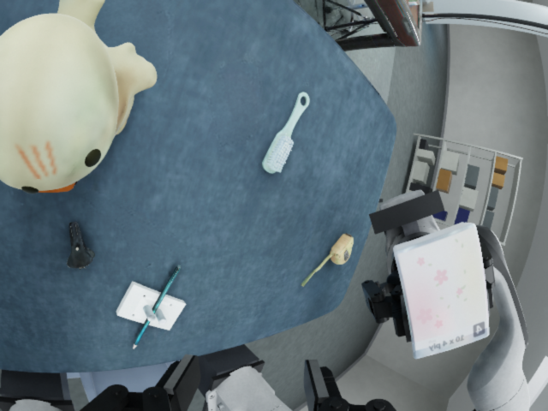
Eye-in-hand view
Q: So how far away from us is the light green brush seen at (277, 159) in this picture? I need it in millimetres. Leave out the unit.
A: 387
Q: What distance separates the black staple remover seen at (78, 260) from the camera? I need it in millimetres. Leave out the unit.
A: 200
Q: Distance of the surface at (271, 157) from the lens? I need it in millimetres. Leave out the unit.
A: 391
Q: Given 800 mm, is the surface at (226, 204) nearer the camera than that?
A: yep
